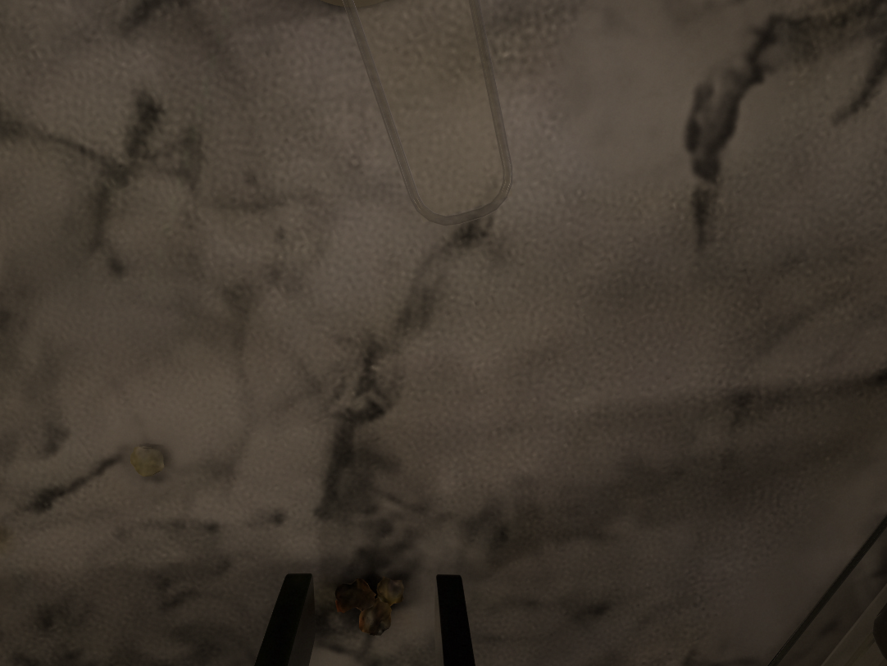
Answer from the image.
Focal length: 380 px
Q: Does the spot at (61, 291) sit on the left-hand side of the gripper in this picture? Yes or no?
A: yes
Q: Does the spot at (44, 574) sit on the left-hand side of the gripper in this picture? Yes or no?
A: yes
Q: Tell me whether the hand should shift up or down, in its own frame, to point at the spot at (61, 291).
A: Go up.
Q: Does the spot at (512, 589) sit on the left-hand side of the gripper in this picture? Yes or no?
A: no
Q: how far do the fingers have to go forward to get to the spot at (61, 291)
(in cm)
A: 0.9 centimetres or so.
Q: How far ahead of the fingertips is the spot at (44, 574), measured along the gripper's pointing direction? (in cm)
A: Estimated 0.8 centimetres.
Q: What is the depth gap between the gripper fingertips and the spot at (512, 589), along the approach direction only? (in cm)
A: Close to 1.0 centimetres.
